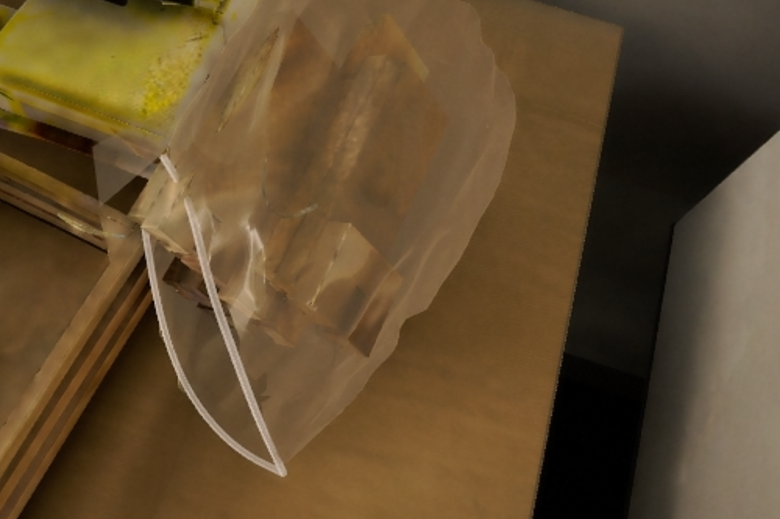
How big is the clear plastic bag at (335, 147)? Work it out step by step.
Physical size ≈ 19.4 cm
Opposite edges: (163, 339), (466, 3)
Apparent size = √((466 − 163)² + (339 − 3)²) = 452 px
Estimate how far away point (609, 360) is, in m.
1.028
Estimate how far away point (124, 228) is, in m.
0.325
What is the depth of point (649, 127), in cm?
58.6
